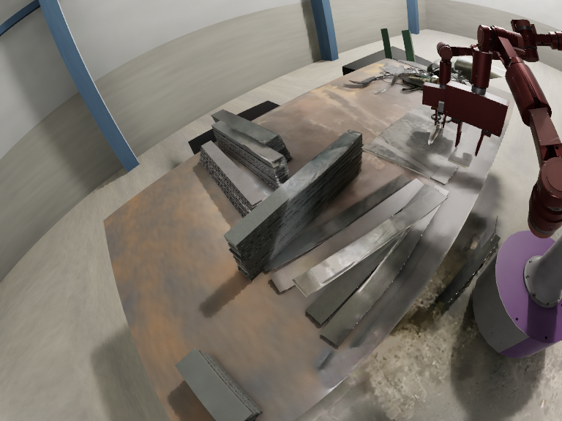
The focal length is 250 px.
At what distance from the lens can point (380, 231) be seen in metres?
0.60

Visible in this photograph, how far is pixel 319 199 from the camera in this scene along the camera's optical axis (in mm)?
667

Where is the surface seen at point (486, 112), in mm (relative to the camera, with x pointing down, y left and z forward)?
(-226, -472, 417)

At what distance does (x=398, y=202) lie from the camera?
651 millimetres

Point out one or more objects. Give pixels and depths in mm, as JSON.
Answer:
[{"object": "flat grey strip", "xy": [321, 278], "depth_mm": 515}]

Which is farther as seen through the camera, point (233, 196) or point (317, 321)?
point (233, 196)

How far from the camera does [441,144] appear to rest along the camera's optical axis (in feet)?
2.57

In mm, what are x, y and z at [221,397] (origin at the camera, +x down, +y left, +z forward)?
(324, 103, 346)

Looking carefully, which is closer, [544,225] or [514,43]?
[544,225]

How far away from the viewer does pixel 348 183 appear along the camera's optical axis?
0.75 m

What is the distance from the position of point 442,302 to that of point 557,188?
985 millimetres

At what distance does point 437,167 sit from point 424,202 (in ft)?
0.64

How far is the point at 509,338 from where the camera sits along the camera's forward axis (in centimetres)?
62.5

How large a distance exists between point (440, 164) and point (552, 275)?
650mm

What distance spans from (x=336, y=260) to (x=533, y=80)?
543 millimetres

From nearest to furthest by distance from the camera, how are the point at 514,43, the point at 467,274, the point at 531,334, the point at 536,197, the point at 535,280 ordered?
the point at 536,197
the point at 514,43
the point at 531,334
the point at 535,280
the point at 467,274

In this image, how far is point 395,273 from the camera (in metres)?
0.52

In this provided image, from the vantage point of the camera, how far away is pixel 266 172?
80.0 cm
